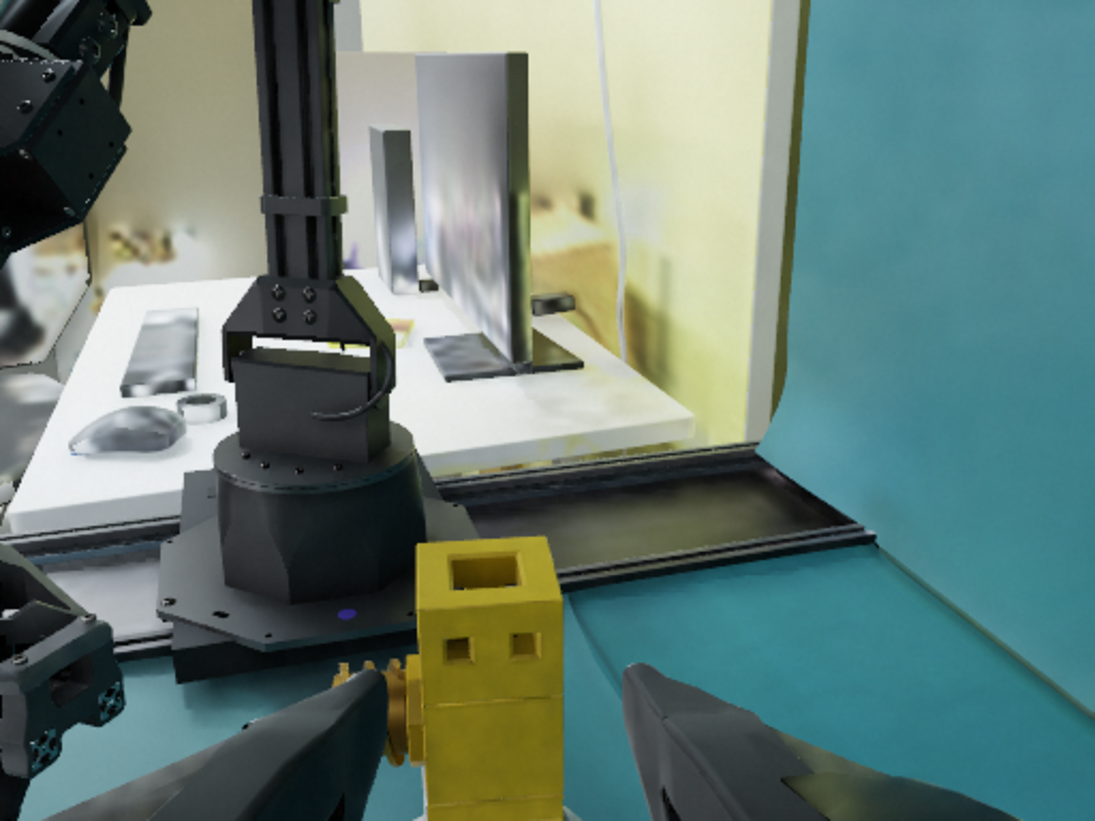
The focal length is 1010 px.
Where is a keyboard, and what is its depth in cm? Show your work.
Location: (176, 362)
Edges: (132, 351), (198, 351)
Span in the image = 198 - 132 = 66 px
Actual span ≈ 8.4 cm
Depth = focal length × actual span / span in the image = 1010 × 8.4 / 66 = 128.5 cm
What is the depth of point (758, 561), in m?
0.714
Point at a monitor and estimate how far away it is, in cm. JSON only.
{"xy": [458, 244], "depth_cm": 132.7}
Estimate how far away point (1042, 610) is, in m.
0.595
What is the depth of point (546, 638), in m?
0.183
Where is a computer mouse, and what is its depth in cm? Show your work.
Location: (170, 430)
Edges: (128, 406), (128, 452)
Span in the image = 452 - 406 = 46 px
Actual span ≈ 4.7 cm
Depth = focal length × actual span / span in the image = 1010 × 4.7 / 46 = 103.2 cm
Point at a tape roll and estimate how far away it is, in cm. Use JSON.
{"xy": [210, 407], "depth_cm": 107.1}
